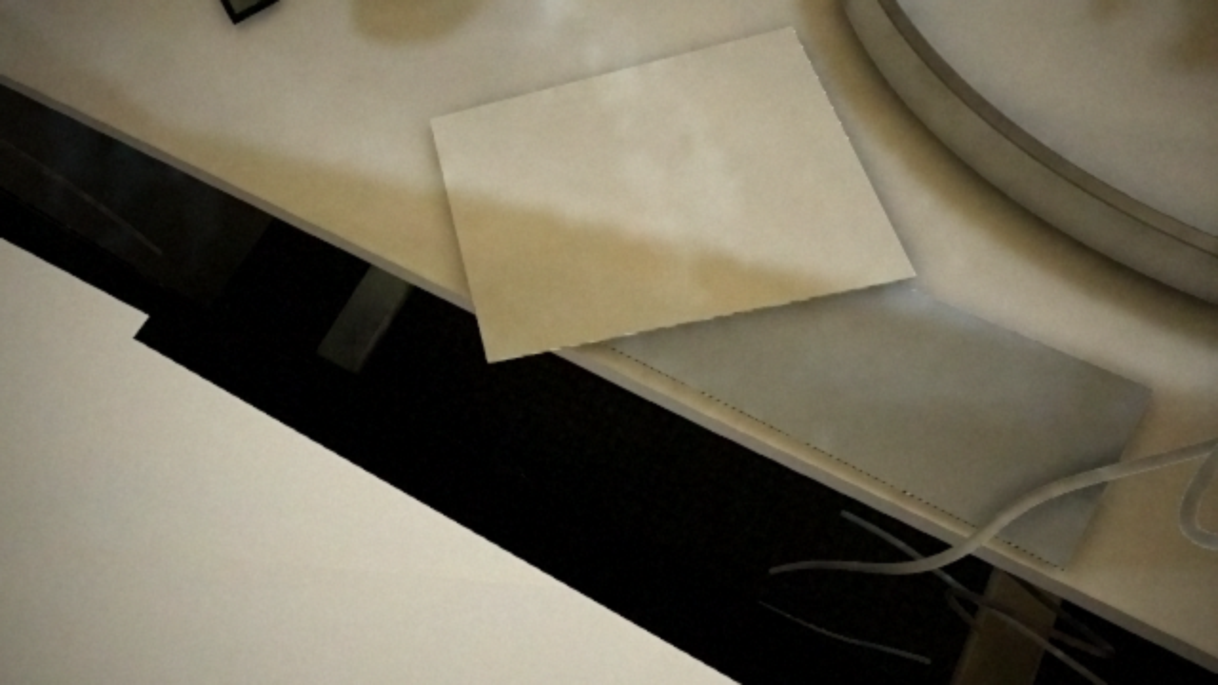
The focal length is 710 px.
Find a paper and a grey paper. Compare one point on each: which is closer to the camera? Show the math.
Paper: at (609, 217), depth ≈ 25.7 cm
Grey paper: at (984, 408), depth ≈ 22.2 cm
Comparison: 22.2 < 25.7
Answer: grey paper
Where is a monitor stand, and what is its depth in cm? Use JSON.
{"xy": [920, 73], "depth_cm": 24.8}
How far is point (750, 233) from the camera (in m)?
0.248
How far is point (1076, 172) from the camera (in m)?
0.225
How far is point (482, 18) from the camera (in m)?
0.300
